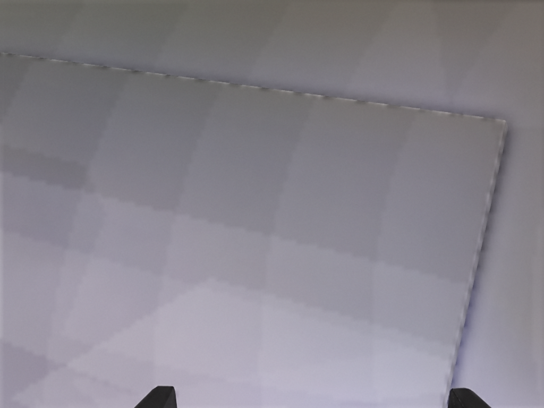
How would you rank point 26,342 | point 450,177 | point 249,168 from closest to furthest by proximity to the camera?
point 450,177 → point 249,168 → point 26,342

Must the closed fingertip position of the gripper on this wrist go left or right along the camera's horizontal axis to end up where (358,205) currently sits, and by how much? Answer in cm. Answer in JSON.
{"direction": "right", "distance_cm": 2.4}

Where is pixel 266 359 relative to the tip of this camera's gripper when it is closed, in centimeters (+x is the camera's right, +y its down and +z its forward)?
(-0.8, 2.2, 13.1)

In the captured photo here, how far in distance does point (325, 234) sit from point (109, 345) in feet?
0.333

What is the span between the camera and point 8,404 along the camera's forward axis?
0.280m

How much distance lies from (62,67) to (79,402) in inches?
5.76

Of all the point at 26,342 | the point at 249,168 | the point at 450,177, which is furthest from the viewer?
the point at 26,342

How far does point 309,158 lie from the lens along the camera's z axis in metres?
0.242

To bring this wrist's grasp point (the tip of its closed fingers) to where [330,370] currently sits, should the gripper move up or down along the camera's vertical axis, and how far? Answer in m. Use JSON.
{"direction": "down", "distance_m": 0.023}

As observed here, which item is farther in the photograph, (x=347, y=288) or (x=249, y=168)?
(x=249, y=168)

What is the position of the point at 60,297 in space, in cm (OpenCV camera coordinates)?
(-9.0, 4.0, 27.8)

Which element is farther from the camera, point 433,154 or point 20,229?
point 20,229

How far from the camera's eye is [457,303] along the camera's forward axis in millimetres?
214

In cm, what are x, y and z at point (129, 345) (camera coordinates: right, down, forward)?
(-5.7, 5.6, 26.1)

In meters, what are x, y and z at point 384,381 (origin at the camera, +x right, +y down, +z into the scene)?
(0.038, 0.060, 0.220)

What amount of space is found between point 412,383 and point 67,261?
0.152 meters

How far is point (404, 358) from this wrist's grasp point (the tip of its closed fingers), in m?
0.119

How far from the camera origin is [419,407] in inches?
8.43

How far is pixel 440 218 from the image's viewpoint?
22.0 cm

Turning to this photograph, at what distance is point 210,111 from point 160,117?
0.023 metres

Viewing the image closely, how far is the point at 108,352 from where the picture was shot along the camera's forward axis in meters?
0.264

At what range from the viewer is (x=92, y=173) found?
0.280 m

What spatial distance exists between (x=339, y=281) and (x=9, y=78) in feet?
0.613

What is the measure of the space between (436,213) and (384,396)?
0.064 meters

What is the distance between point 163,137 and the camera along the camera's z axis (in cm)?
26.8

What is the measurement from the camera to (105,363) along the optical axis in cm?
26.4

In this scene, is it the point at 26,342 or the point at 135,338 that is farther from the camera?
the point at 26,342
